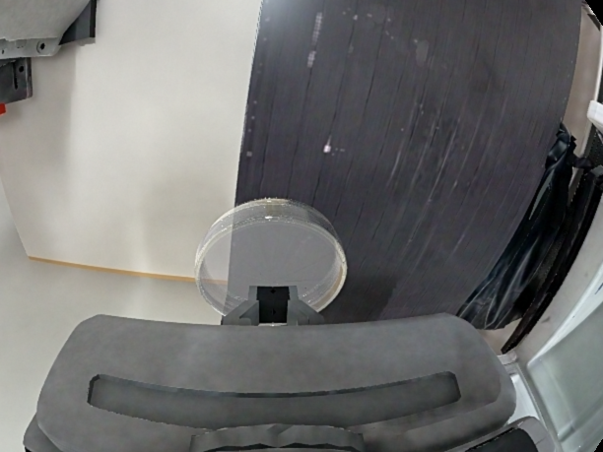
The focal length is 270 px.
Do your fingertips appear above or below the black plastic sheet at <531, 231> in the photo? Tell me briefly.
In the photo, the fingertips are below the black plastic sheet at <531, 231>.
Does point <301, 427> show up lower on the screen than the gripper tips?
Yes.
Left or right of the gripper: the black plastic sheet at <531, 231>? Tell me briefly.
Right.
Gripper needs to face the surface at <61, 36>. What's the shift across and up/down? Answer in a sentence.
23.2 cm to the left and 23.2 cm up should do it.
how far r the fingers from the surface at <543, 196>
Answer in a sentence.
It's 25.8 cm.
